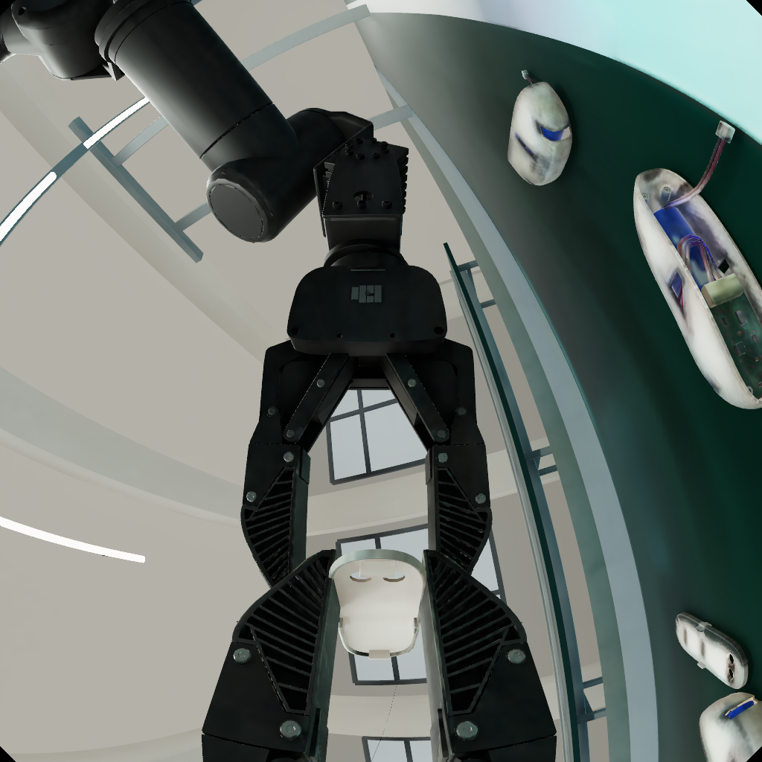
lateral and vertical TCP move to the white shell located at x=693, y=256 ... right: 0.115 m; up: 0.116 m
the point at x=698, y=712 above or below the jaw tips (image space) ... below
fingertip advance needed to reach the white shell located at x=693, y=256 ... 0.010 m
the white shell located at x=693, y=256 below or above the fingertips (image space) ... above
